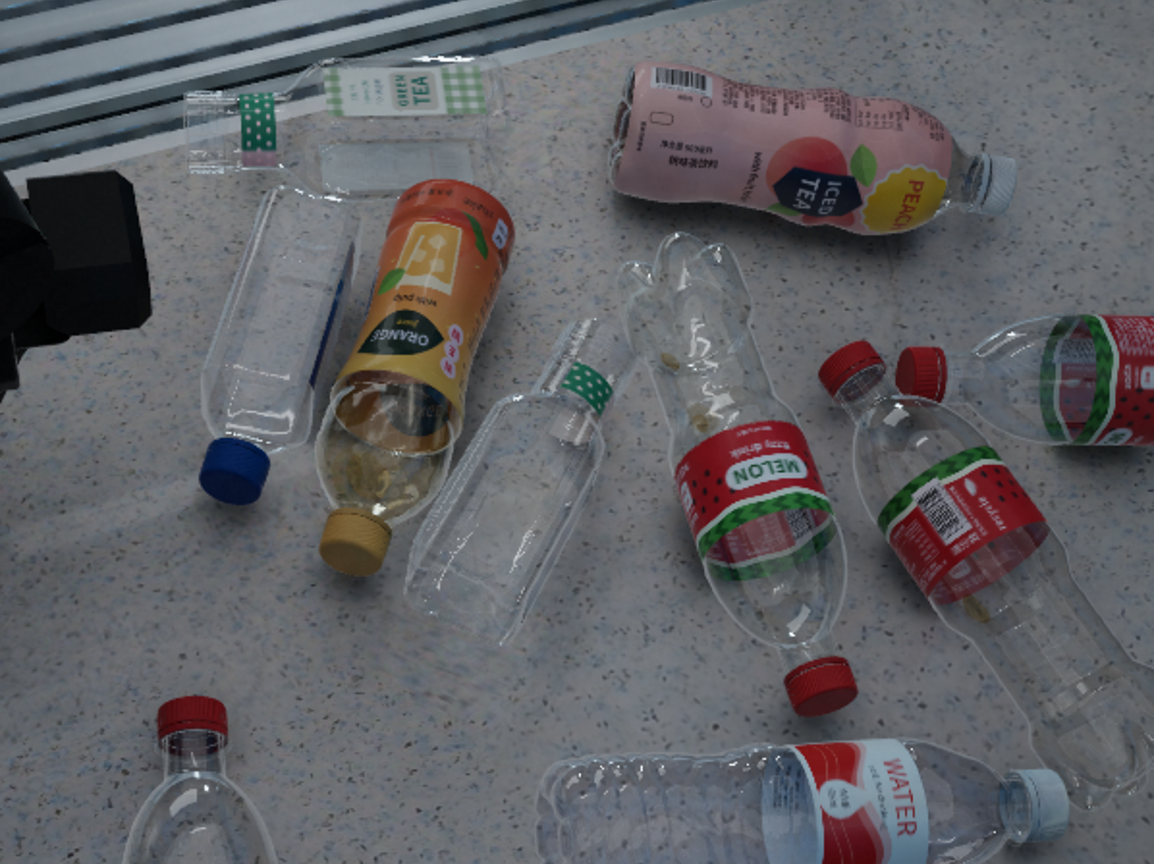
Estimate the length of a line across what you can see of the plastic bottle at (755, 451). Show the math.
Actual size ≈ 6.2 cm
Edges: (673, 479), (804, 435)
Apparent size = sqrt((804 - 673)^2 + (479 - 435)^2) = 138 px
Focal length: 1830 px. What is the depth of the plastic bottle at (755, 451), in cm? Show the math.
Depth = focal length * actual size / apparent size = 1830 * 6.2 / 138 = 82.2 cm
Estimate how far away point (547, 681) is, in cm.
82.4
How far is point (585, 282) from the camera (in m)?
0.933
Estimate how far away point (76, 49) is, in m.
0.980
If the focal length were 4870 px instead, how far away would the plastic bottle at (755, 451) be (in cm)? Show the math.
Depth = focal length * actual size / apparent size = 4870 * 6.2 / 138 = 218.8 cm
